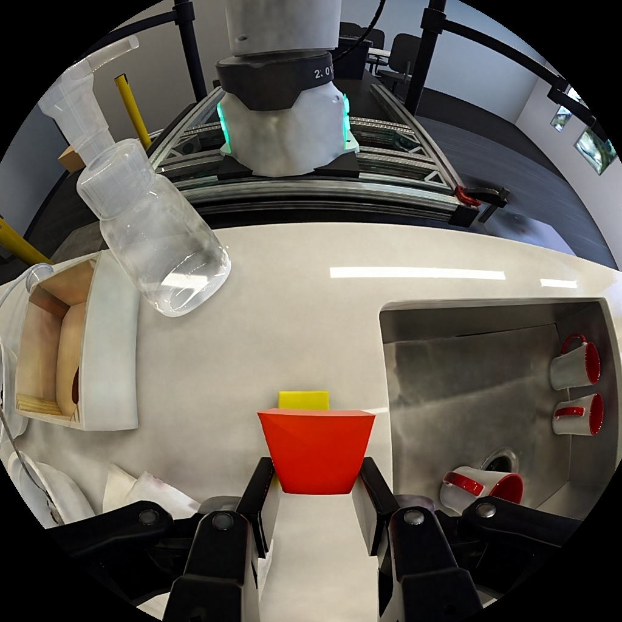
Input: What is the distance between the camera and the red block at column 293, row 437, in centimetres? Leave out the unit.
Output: 7.4
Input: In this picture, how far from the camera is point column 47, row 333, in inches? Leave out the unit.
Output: 5.4
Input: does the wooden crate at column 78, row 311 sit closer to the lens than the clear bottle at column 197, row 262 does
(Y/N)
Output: N
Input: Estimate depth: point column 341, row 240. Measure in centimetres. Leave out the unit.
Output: 20.8
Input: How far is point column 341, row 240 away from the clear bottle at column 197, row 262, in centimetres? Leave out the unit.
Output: 12.6
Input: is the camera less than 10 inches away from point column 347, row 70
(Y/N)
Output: N
